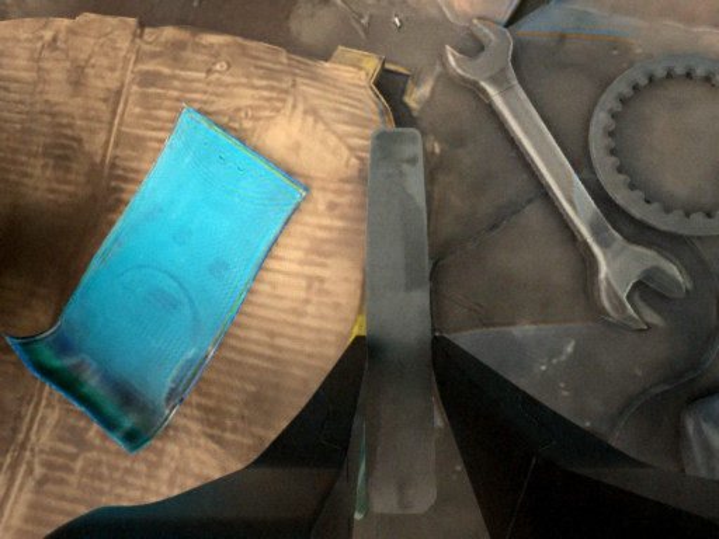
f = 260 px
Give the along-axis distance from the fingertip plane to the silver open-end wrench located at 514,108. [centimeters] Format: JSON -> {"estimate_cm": 10.5}
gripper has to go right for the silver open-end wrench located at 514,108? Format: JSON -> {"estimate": true}
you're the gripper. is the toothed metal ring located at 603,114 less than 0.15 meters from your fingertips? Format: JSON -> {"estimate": false}
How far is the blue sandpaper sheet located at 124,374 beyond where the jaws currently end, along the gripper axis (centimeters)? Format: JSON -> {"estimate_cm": 3.2}
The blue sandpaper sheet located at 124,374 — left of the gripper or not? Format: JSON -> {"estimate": true}
